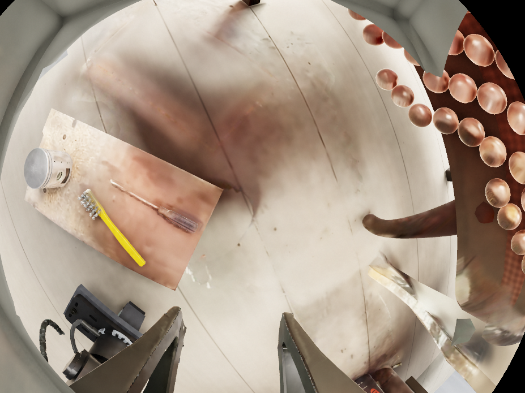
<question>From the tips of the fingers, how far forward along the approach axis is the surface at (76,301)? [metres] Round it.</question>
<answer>Still 0.10 m.</answer>
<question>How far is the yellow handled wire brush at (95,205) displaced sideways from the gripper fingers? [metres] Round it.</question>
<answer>Maybe 0.20 m to the left.</answer>
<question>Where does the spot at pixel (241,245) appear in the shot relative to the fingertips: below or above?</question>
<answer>The spot at pixel (241,245) appears above the fingertips in the shot.</answer>
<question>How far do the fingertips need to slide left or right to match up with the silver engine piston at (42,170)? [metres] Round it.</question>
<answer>Close to 0.24 m to the left.</answer>
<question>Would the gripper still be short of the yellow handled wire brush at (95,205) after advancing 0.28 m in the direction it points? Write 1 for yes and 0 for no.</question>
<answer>0</answer>
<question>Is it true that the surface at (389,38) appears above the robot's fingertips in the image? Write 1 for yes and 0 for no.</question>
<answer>1.</answer>
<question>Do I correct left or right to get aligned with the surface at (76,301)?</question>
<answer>The surface at (76,301)? left.</answer>
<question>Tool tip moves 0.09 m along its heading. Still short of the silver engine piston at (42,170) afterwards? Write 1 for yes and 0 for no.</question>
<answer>1</answer>
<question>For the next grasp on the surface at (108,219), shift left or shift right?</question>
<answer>It's left for the surface at (108,219).</answer>
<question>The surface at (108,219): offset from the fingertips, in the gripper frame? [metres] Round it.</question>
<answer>Shift 0.18 m to the left, 0.03 m down and 0.16 m forward.</answer>
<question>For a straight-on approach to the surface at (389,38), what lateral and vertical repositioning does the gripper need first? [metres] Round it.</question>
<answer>0.10 m to the right and 0.15 m up.</answer>
